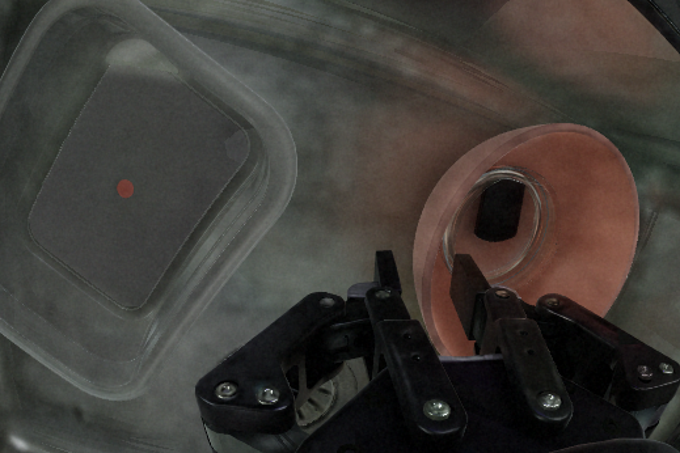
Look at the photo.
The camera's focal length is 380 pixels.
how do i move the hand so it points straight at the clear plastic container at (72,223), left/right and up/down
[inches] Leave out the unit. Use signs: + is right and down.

[-7.9, -0.6]

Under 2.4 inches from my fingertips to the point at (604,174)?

no

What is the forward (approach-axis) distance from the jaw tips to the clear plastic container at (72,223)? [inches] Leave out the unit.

0.9

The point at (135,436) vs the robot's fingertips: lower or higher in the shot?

lower

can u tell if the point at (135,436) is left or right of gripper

left

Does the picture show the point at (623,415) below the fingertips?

yes

